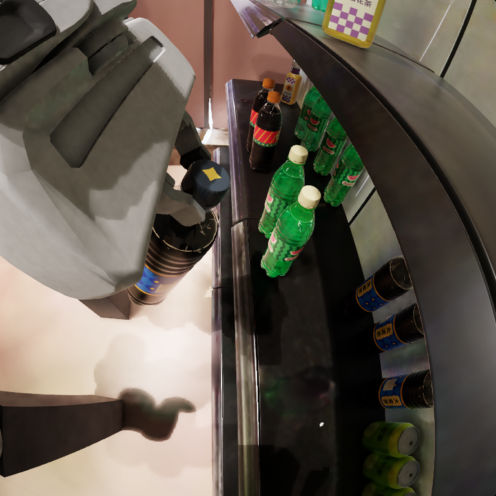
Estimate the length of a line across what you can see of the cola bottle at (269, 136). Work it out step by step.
Real size ≈ 6.2 cm
Edge pixels: (253, 133), (278, 138)
Size in the image = √((278 - 253)² + (138 - 133)²) = 25 px
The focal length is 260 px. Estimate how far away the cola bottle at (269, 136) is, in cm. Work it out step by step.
Depth = focal length · real size / size in the image = 260 · 6.2 / 25 = 64.5 cm
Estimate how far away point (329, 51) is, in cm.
14.7
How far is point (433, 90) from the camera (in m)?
0.147
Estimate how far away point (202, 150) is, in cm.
17.6
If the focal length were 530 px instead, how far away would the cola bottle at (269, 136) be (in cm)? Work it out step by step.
Depth = focal length · real size / size in the image = 530 · 6.2 / 25 = 131.4 cm
